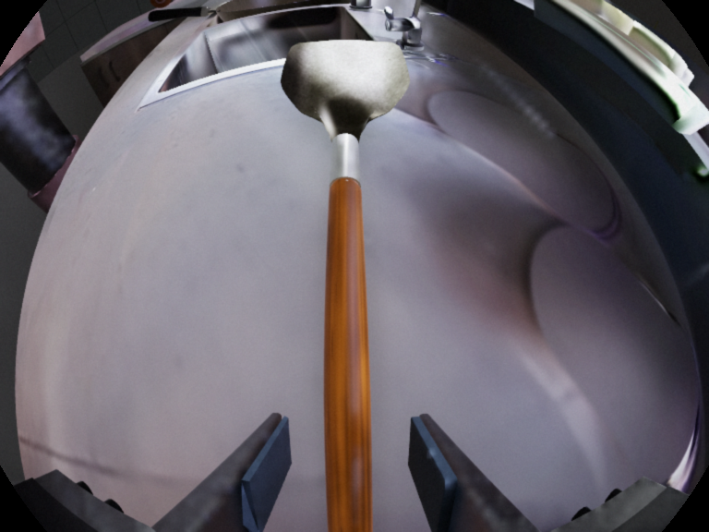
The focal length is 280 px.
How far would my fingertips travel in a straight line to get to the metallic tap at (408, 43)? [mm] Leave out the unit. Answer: 422
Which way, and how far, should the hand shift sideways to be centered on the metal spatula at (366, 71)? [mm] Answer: right 12
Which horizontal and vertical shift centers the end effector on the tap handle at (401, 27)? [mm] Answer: right 62, then up 394
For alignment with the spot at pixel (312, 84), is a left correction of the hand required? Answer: Yes.
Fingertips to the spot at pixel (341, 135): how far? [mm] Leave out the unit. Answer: 177
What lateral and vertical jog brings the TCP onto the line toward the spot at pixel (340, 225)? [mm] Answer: left 6, then up 92
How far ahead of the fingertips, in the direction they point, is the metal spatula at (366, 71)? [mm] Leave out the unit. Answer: 76
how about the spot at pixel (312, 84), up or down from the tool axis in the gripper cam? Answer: up
